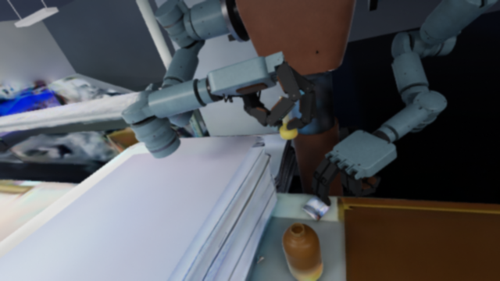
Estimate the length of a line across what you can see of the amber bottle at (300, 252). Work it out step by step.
True size ≈ 6.3 cm
Edges: (285, 255), (320, 249)
Size in the image = sqrt((320 - 285)^2 + (255 - 249)^2) = 36 px
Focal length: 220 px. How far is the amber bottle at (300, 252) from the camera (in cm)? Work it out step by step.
Distance = focal length * true size / size in the image = 220 * 6.3 / 36 = 38.5 cm
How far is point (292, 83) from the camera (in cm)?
28.8
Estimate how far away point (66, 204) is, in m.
0.521
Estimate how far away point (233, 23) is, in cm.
59.5
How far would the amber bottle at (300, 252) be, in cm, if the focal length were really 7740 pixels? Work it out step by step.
Distance = focal length * true size / size in the image = 7740 * 6.3 / 36 = 1354.5 cm
